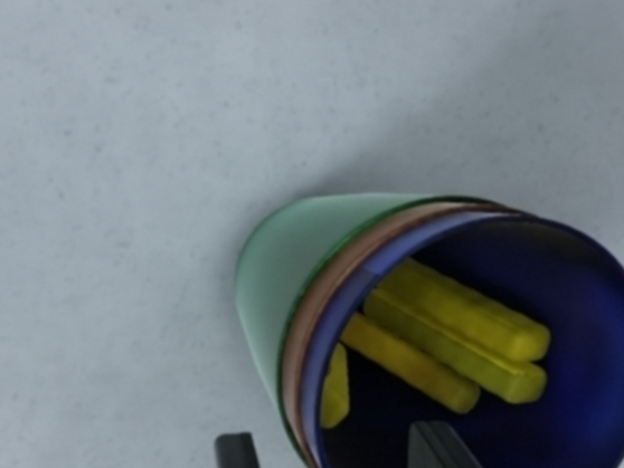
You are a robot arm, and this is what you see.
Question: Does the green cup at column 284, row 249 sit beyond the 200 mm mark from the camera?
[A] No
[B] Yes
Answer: B

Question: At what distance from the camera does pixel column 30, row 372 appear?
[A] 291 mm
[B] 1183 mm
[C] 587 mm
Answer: A

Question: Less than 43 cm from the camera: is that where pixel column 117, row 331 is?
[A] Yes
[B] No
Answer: A

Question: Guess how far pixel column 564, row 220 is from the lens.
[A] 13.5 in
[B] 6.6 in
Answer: A

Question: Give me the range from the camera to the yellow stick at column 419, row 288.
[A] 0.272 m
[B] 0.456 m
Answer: A

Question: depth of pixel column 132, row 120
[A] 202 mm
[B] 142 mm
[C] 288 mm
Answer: C

